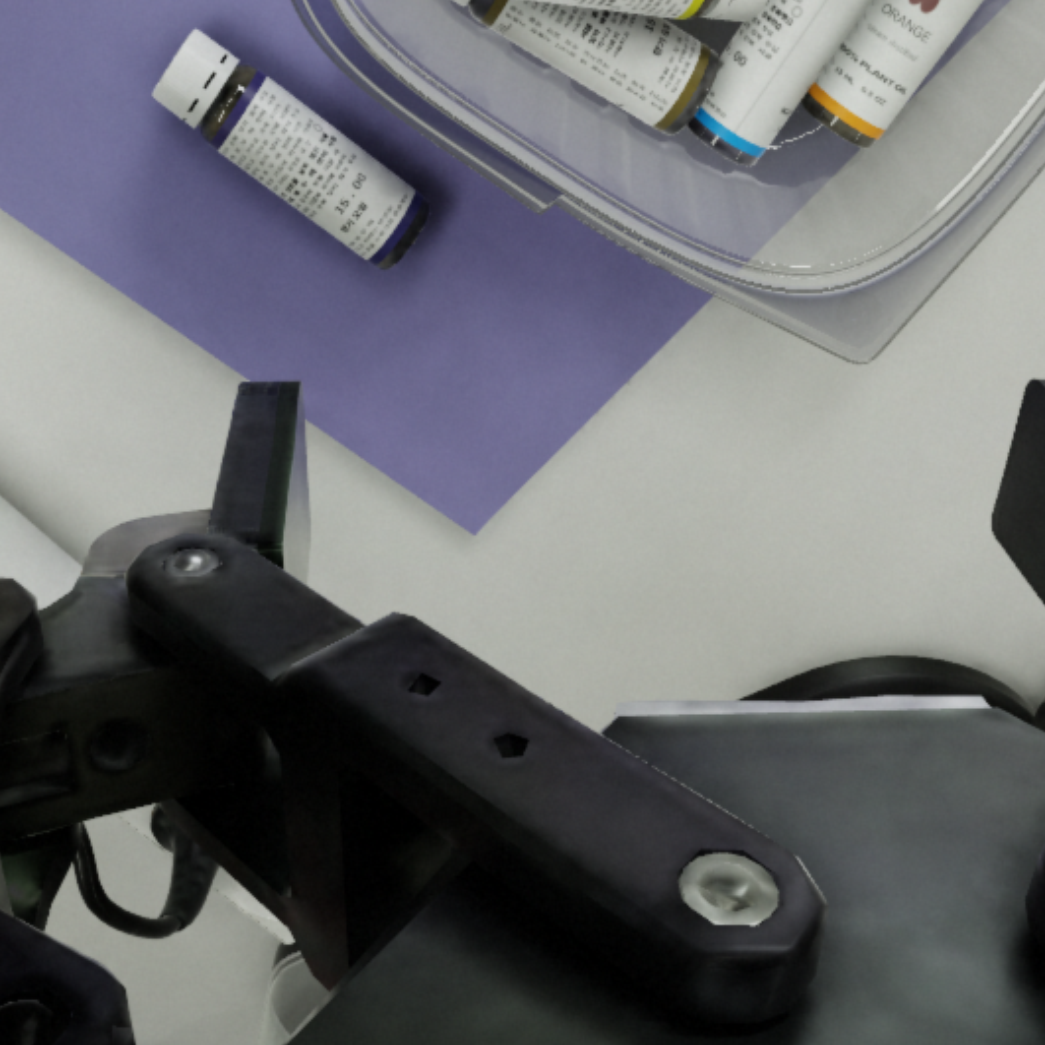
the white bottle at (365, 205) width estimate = 2 cm
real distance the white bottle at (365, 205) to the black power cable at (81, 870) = 21 cm
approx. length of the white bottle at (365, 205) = 6 cm
